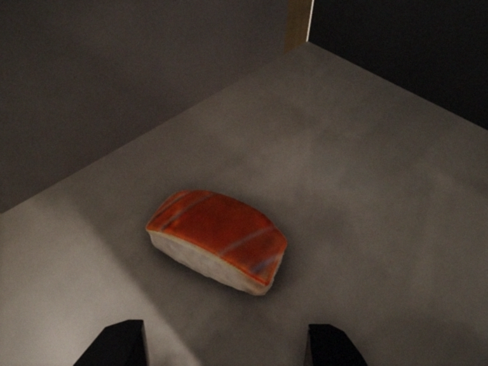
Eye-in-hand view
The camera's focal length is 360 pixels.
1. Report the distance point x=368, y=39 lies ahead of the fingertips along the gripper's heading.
approximately 7.0 inches
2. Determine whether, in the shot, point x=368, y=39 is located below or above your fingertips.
above
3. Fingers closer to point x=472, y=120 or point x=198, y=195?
point x=198, y=195
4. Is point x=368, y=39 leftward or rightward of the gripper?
right
